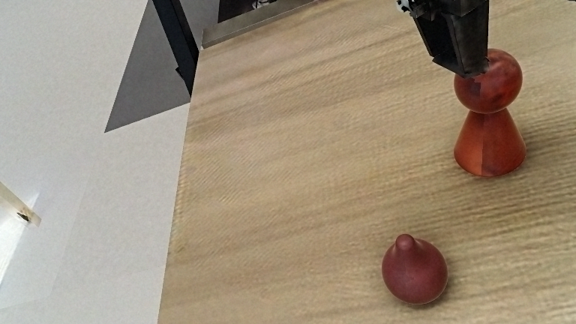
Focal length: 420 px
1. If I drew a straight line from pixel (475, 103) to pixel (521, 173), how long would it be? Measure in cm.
~6.0 cm
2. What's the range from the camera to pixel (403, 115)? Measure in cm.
~29.6 cm
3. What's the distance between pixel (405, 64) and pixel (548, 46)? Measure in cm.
~9.6 cm
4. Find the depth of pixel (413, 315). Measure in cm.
~21.0 cm
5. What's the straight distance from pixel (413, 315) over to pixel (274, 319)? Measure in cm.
~7.6 cm
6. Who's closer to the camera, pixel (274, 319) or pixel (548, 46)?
Pixel (274, 319)
